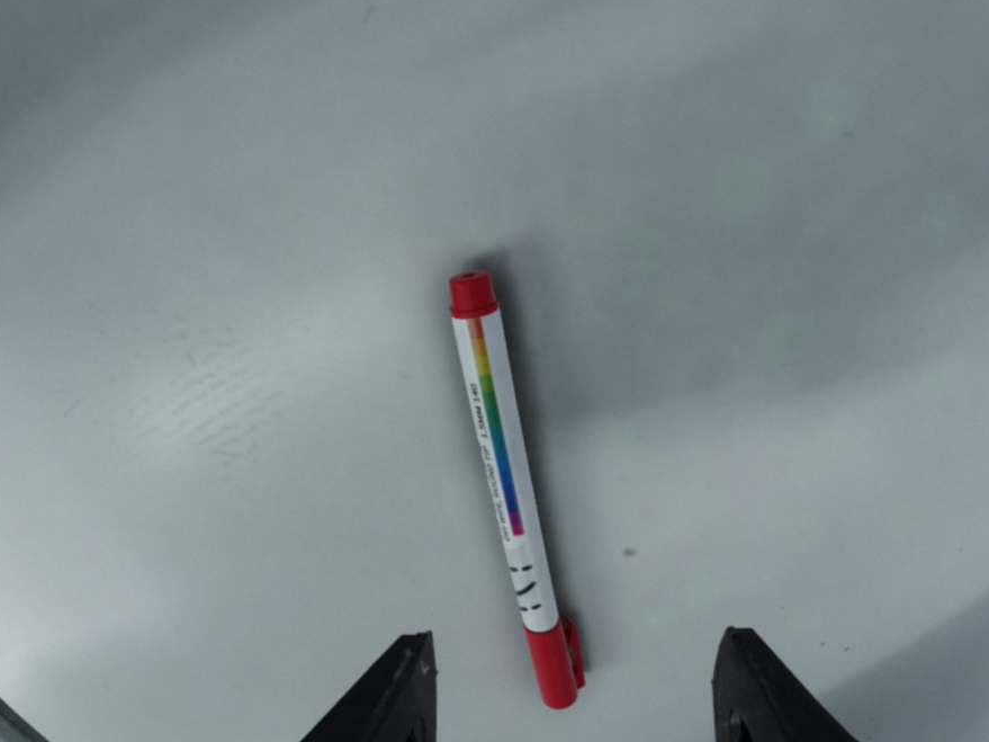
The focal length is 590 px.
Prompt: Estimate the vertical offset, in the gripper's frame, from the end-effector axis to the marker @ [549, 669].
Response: Down 6.3 centimeters

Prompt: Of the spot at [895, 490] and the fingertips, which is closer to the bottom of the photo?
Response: The fingertips

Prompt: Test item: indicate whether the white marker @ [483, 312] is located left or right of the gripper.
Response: Left

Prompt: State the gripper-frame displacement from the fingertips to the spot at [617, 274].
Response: Right 0.9 centimeters, then up 5.1 centimeters, then forward 6.1 centimeters

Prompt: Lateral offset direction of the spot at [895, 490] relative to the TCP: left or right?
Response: Right

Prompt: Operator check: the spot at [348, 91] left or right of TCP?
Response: Left

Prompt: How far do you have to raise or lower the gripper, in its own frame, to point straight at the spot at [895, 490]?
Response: Down 2.0 centimeters

